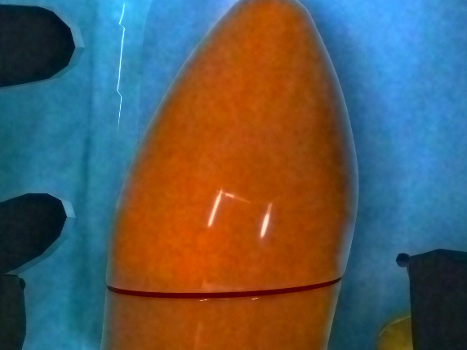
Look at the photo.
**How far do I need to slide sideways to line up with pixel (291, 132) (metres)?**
0.011 metres right

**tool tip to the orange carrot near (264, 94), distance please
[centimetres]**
Approx. 2.7 centimetres

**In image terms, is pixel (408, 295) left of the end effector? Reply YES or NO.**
NO

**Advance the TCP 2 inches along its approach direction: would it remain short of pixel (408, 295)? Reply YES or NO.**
NO

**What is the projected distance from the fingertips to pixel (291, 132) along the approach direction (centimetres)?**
Approx. 0.7 centimetres

